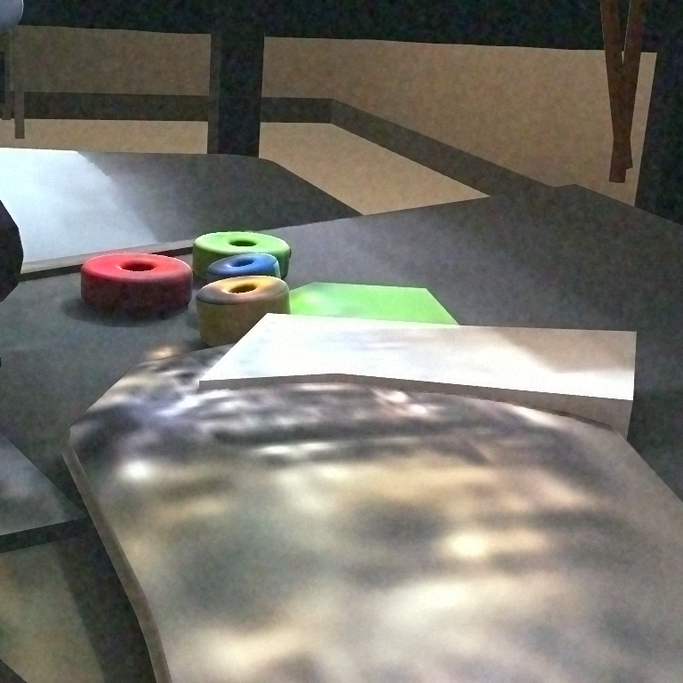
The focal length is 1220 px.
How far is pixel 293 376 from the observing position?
0.286 metres

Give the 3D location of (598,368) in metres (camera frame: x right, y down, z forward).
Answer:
(0.065, 0.007, 0.308)

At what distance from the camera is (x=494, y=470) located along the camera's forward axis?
248 mm

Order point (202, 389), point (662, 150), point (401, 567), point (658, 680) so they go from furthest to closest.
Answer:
point (662, 150) → point (202, 389) → point (401, 567) → point (658, 680)

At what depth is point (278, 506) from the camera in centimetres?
22.4

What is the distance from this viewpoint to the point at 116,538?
21.9cm

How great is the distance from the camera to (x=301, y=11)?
57.80 inches

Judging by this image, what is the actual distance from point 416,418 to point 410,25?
1328mm

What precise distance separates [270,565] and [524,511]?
0.177 ft

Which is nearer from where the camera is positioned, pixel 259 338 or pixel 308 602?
pixel 308 602

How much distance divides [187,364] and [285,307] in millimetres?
58

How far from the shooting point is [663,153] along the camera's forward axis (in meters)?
1.611

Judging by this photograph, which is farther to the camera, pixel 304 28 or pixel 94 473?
pixel 304 28

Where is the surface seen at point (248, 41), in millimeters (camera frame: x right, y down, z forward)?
(-104, -336, 1362)

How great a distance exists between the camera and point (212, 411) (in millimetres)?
266

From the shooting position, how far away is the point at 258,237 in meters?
0.436

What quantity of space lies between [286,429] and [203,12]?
124.1cm
